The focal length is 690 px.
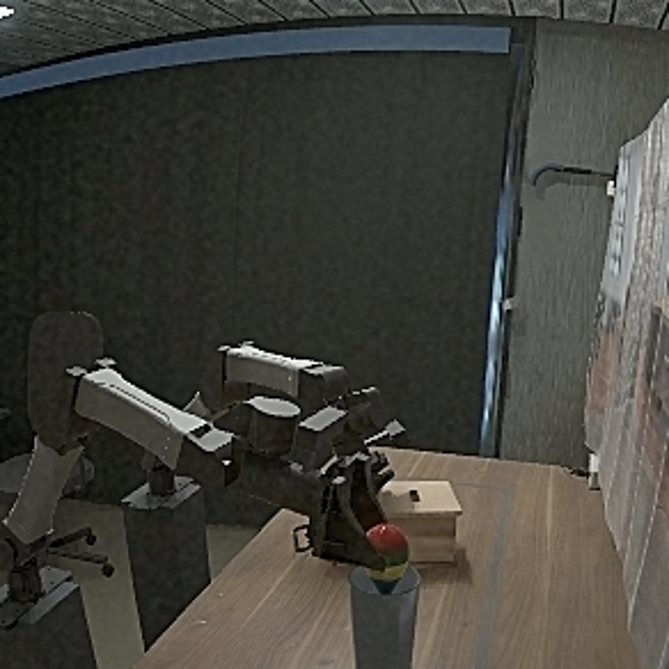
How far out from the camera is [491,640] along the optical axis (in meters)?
0.931

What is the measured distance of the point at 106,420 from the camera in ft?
2.957

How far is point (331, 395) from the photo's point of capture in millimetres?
1184

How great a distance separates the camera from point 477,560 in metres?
1.195

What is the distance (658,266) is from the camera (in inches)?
39.65

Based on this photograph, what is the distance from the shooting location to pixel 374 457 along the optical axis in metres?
1.209

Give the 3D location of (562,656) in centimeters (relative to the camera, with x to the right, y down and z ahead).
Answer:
(32.1, 45.9, 87.7)

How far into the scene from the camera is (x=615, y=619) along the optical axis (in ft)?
3.173

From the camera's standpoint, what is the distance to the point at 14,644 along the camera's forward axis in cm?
100.7

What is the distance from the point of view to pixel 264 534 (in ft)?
4.312

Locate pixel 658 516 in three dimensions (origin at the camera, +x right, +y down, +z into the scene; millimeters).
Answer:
(402, 220, 773)

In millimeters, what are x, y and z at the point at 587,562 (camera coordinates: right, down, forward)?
(466, 418, 1172)

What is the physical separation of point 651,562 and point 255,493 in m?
0.507
